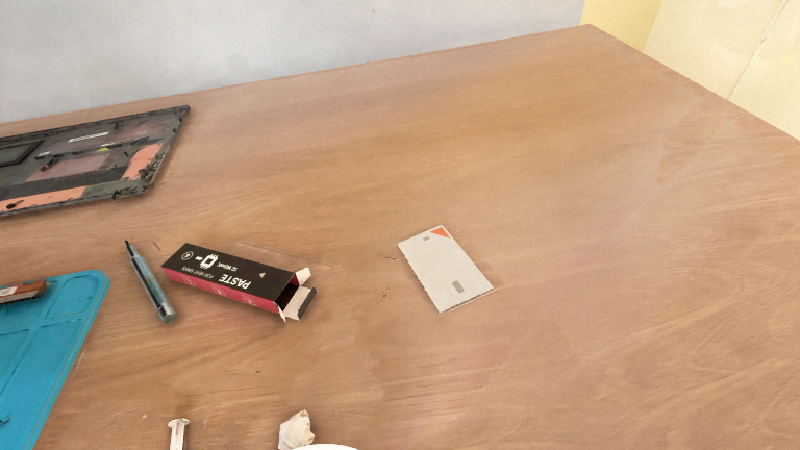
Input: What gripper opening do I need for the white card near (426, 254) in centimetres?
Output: 5.3 centimeters
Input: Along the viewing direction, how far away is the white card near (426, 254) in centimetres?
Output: 33.8 centimeters
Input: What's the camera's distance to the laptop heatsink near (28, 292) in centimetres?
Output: 34.3 centimeters
